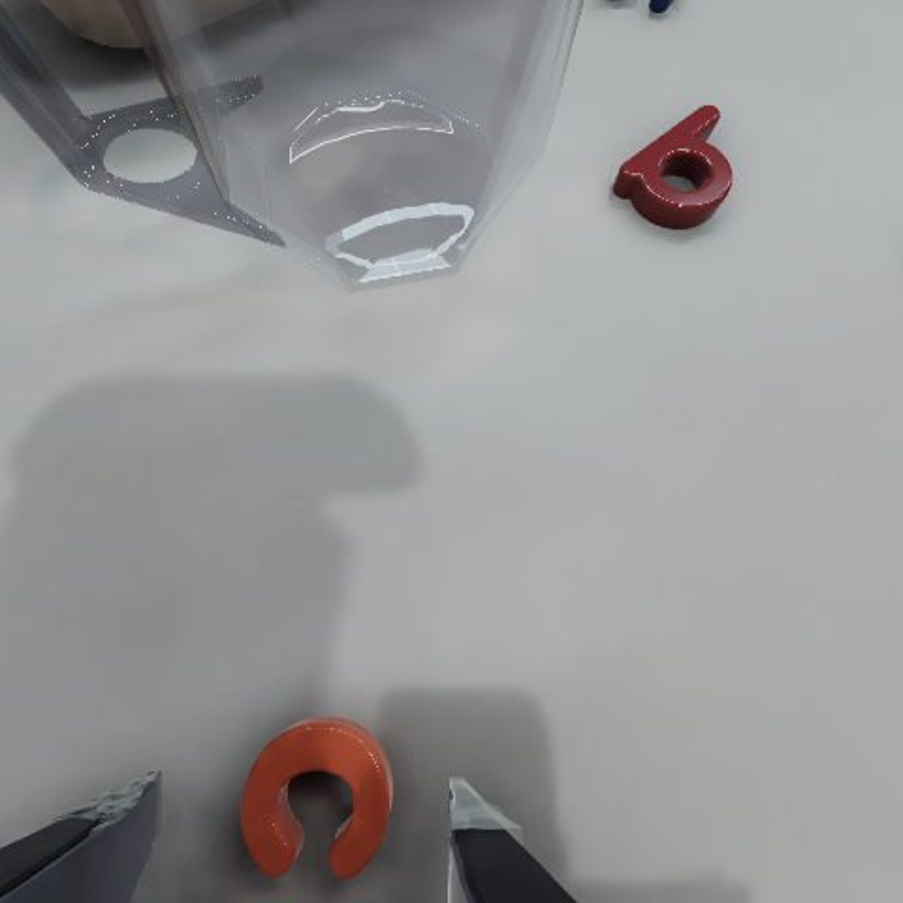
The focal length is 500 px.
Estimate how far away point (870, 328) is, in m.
0.113
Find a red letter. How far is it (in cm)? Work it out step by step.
Pixel: (683, 162)
Endpoints: (657, 139), (712, 215)
Apparent size = √((712 - 657)² + (215 - 139)²) = 94 px
Real size ≈ 2.3 cm
Depth = focal length × real size / apparent size = 500 × 2.3 / 94 = 12.2 cm
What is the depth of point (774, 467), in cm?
10.3
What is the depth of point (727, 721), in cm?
8.8
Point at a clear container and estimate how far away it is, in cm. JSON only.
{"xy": [403, 123], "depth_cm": 7.2}
